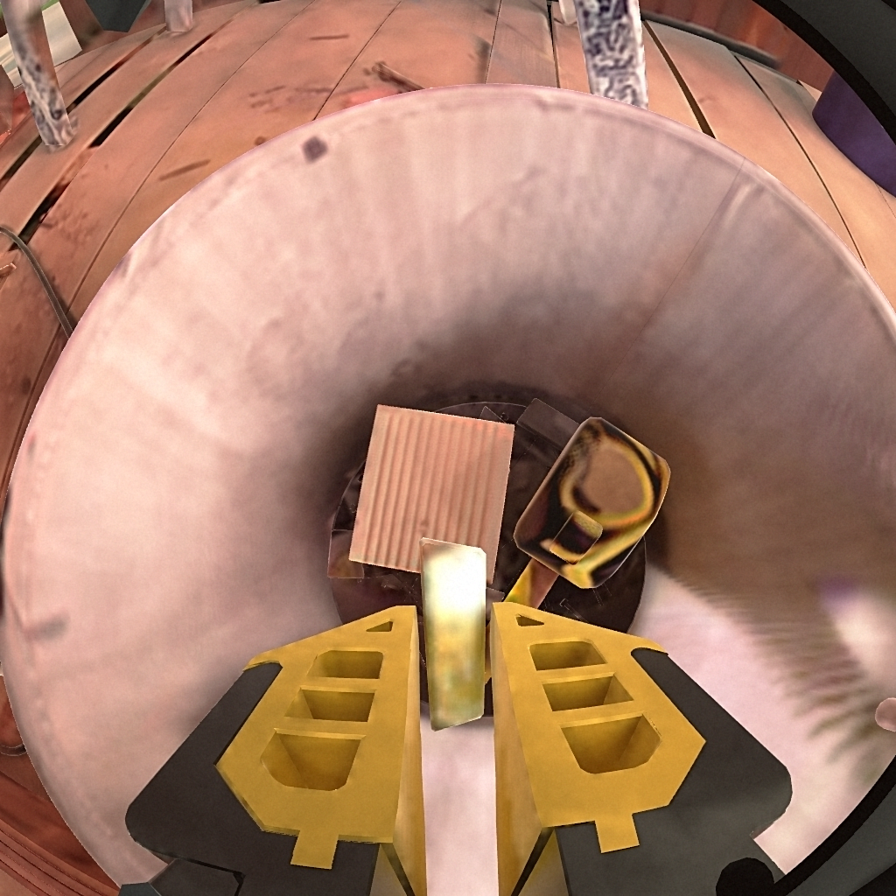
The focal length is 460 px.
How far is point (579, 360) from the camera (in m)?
0.236
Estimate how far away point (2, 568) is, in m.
0.076
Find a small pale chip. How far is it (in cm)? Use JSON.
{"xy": [450, 636], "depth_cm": 8.9}
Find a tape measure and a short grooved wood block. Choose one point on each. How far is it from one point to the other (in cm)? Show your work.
Tape measure: pixel (565, 517), depth ≈ 20.3 cm
Short grooved wood block: pixel (402, 478), depth ≈ 21.8 cm
Gap in the image plane ≈ 7.7 cm
Depth gap = 21.8 - 20.3 = 1.5 cm
Straight-line distance = √(gap in the image plane² + depth gap²) = √(7.7² + 1.5²) = 7.8 cm
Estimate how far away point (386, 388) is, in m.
0.247
